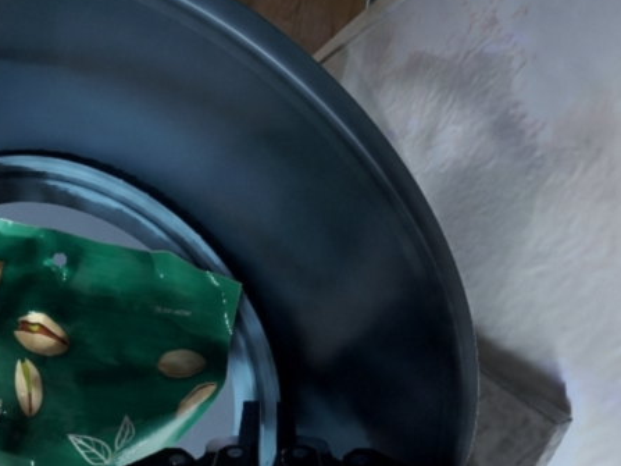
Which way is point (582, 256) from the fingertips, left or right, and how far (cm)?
right 18.3 centimetres
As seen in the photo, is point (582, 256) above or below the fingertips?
above
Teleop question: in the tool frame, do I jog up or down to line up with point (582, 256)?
up
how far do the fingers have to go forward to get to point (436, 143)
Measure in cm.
about 19.2 centimetres
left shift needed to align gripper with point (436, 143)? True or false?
false
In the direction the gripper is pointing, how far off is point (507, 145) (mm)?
about 96 millimetres
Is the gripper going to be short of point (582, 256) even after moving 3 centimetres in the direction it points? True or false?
false
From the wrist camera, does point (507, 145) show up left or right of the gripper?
right
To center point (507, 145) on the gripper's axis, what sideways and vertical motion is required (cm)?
right 18.3 centimetres / up 14.1 centimetres
